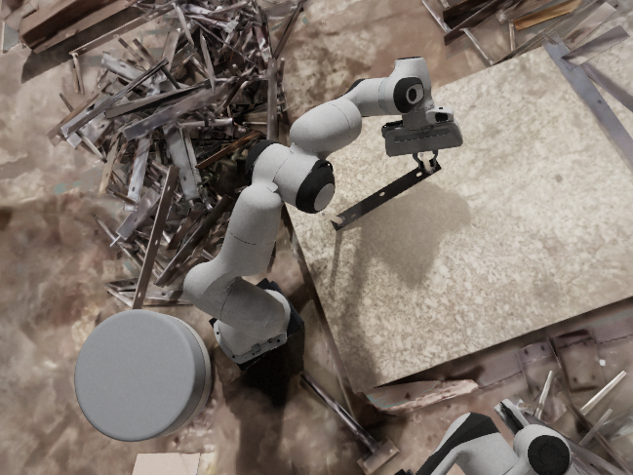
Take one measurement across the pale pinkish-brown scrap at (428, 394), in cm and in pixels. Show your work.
Actual span ≈ 28.0 cm
Opposite edges: (372, 403), (478, 387)
Span in the image = √((478 − 372)² + (403 − 387)²) = 107 px
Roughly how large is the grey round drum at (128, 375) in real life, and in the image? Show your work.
Actual span ≈ 37.6 cm
Opposite edges: (74, 375), (211, 375)
Span in the image = 211 − 74 = 137 px
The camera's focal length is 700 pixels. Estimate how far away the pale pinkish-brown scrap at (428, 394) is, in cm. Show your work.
Depth = focal length × actual span / span in the image = 700 × 28.0 / 107 = 183.2 cm
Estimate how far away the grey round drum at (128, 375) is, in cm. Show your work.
Depth = focal length × actual span / span in the image = 700 × 37.6 / 137 = 192.1 cm
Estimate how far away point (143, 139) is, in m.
2.027
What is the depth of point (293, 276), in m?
2.030
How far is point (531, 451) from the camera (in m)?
1.186
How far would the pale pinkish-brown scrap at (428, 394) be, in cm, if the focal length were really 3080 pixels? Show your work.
Depth = focal length × actual span / span in the image = 3080 × 28.0 / 107 = 806.0 cm
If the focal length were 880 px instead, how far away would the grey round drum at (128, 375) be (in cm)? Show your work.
Depth = focal length × actual span / span in the image = 880 × 37.6 / 137 = 241.5 cm
